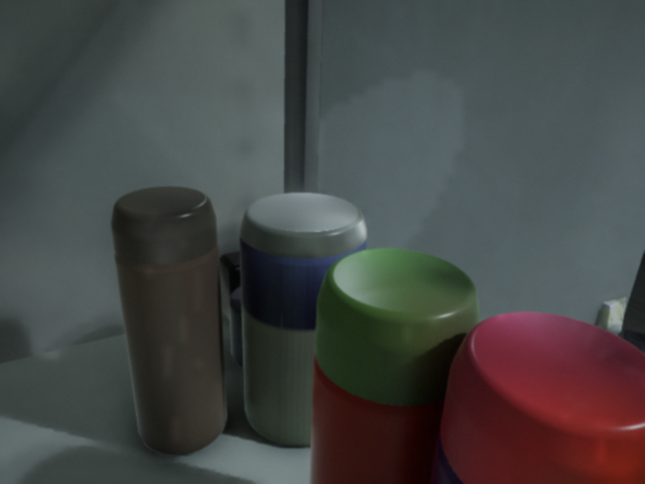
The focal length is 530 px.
which one closer to camera, the spot at pixel (341, 73) or the brown cylindrical container near (172, 362)? Answer in a sentence.
When the spot at pixel (341, 73) and the brown cylindrical container near (172, 362) are compared by distance to the camera, the closer is the brown cylindrical container near (172, 362).
Determine whether the spot at pixel (526, 281) is located at a distance greater than 0.27 m from the camera. Return a boolean.
true
Estimate, in the real 3D scene, the distance from the brown cylindrical container near (172, 362) to the spot at pixel (518, 357). Answer in m. No need to be exact. Answer in a sentence.
The 3D distance between the brown cylindrical container near (172, 362) and the spot at pixel (518, 357) comes to 0.14 m.
How far does the spot at pixel (247, 361) lie from the point of view of this shot (m)? No need to be exact. Answer in a sentence.
The estimated depth of the spot at pixel (247, 361) from the camera is 0.23 m.
how far is it the spot at pixel (248, 256) to the spot at pixel (341, 73)
Answer in m. No need to be exact. Answer in a sentence.
Measured point to point, the spot at pixel (248, 256) and the spot at pixel (341, 73) are 0.16 m apart.
How far does the spot at pixel (248, 256) lie from the point of view of this shot (m)? No need to be exact. Answer in a sentence.
Relative to the camera, the spot at pixel (248, 256) sits at a depth of 0.20 m.
